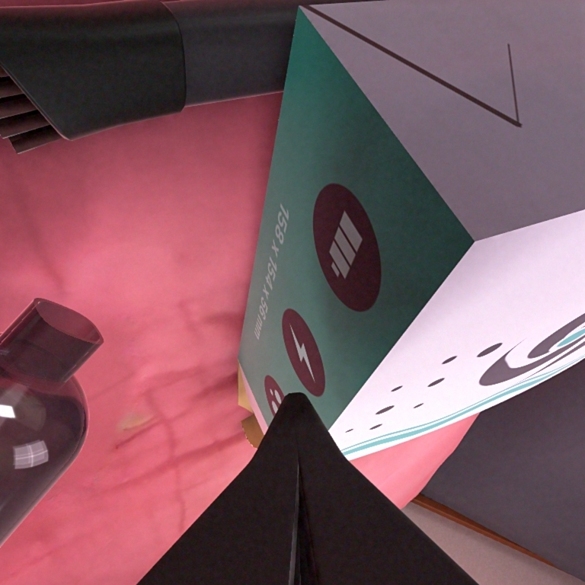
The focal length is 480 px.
Q: State whether the spot at (193, 61) appears left or right of the gripper.
A: left
Q: Is 0.2 m more than the distance from the fingertips to the spot at (505, 378)? Yes or no?
A: yes
Q: I want to touch the spot at (322, 237). How should I move, in my own frame?
A: 0.01 m to the right, 0.04 m up, 0.01 m forward
Q: Quick one: depth of the spot at (193, 61)?
A: approx. 0.10 m
Q: Relative to the claw's center line in the wrist camera, how far up or down is the spot at (193, 61)?
A: 0.07 m up
